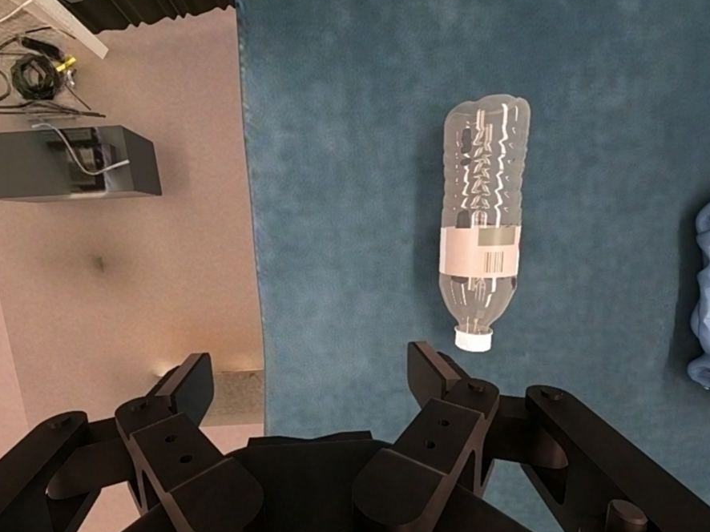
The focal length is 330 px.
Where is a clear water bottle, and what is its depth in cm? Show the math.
Pixel: (486, 215)
Endpoints: (470, 333), (489, 95)
Apparent size = √((489 − 470)² + (333 − 95)²) = 239 px
Actual size ≈ 19.6 cm
Depth = focal length × actual size / apparent size = 330 × 19.6 / 239 = 27.1 cm
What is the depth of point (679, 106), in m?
0.315
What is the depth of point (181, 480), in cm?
6.2
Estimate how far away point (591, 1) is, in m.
0.295
